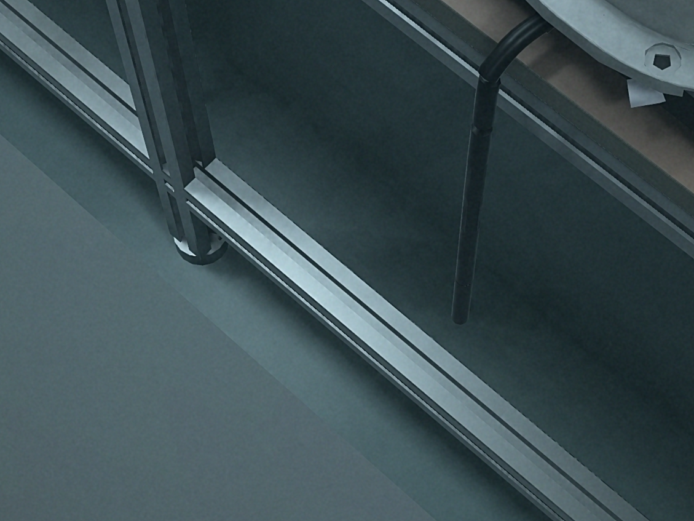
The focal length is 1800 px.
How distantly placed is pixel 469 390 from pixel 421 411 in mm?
178

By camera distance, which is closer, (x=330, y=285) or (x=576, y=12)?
(x=576, y=12)

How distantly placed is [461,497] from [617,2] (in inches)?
32.04

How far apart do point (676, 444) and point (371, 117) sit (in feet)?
1.371

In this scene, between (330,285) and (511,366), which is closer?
(330,285)

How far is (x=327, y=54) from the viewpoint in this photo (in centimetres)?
173.4

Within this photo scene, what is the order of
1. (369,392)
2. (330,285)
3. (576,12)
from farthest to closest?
(369,392), (330,285), (576,12)

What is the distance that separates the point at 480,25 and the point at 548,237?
31.44 inches

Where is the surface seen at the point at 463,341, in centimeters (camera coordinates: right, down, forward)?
(10.5, 7.2, 161.6)

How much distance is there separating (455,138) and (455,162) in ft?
0.084

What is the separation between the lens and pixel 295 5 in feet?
5.761

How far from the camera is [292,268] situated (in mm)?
1463

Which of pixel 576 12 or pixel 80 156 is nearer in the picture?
pixel 576 12

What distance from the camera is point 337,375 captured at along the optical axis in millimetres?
1606

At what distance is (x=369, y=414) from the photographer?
1.591 meters

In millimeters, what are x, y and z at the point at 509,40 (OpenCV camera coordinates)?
(76, -102, 840)

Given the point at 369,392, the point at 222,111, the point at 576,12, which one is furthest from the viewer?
the point at 222,111

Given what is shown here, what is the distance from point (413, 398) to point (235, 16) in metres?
0.488

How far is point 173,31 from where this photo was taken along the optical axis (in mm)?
1305

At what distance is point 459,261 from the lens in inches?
41.14

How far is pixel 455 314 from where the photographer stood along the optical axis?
111.8 centimetres

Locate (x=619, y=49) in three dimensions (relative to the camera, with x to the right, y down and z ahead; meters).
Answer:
(0.123, -0.095, 0.811)

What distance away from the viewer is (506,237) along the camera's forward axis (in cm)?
165.5
